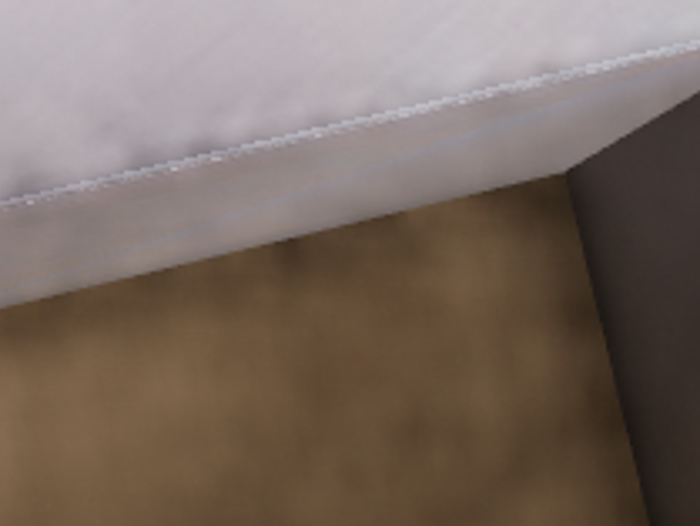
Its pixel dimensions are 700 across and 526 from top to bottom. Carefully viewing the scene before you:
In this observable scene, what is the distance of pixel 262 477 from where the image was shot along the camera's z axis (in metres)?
0.182

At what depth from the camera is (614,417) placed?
0.597 ft

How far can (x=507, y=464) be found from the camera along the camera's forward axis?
182 millimetres

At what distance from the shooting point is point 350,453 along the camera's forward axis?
0.182 meters

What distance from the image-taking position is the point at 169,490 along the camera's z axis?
18.2 cm

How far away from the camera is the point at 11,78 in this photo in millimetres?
91

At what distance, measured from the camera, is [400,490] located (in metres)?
0.182

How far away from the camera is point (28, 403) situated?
0.183 metres

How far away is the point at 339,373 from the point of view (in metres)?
0.183

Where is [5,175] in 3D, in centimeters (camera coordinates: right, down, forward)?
(-1.9, -0.5, 9.1)
